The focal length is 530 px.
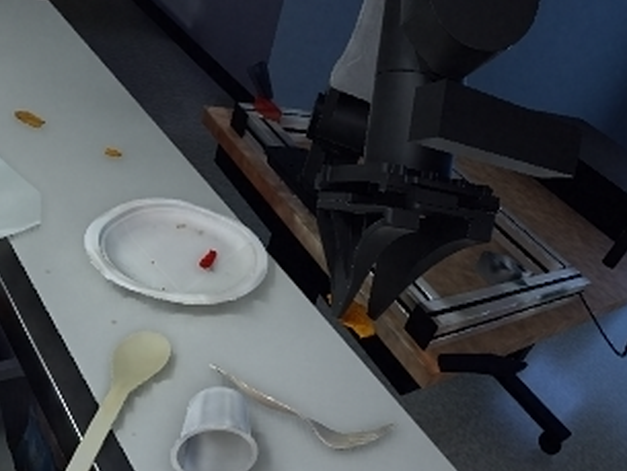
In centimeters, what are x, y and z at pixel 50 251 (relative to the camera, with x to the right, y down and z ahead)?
(-20.3, 1.8, 49.0)

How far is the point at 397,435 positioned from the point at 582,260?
68.4 cm

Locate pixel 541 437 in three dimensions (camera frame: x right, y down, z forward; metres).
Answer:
(0.770, 0.674, 1.582)

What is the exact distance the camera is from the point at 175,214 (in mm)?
562

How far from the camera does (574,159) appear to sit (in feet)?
0.849

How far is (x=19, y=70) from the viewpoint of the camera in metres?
0.734

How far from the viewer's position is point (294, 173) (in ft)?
2.377

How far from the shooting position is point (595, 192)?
107.3 centimetres

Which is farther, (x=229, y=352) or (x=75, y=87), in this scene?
(x=75, y=87)

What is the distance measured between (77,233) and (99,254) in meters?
0.053

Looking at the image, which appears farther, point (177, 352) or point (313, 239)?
point (313, 239)

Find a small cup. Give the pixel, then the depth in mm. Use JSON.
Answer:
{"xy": [229, 451], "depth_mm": 362}

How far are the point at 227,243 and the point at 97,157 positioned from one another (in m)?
0.176

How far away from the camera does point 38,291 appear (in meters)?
0.450

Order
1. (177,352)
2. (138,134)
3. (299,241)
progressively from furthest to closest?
(299,241), (138,134), (177,352)

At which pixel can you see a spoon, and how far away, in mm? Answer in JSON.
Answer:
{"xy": [140, 358], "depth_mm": 416}

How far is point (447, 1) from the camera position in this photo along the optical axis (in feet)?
0.788

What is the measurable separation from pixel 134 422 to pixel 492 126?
297 mm

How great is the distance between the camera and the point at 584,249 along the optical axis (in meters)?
0.960

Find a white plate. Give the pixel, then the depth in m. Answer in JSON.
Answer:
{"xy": [181, 231], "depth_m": 0.558}
